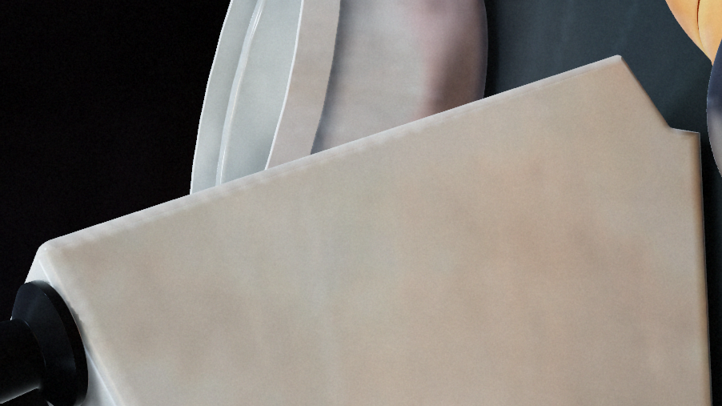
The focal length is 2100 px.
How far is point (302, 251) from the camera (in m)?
0.387
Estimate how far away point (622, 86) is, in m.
0.432
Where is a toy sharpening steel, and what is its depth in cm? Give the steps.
Location: (53, 345)
Edge pixels: (44, 281), (44, 398)
Span in pixels = 398 - 281 = 117 px
Actual span ≈ 2.1 cm
Depth = focal length * actual span / span in pixels = 2100 * 2.1 / 117 = 37.7 cm
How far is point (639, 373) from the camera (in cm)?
40.1
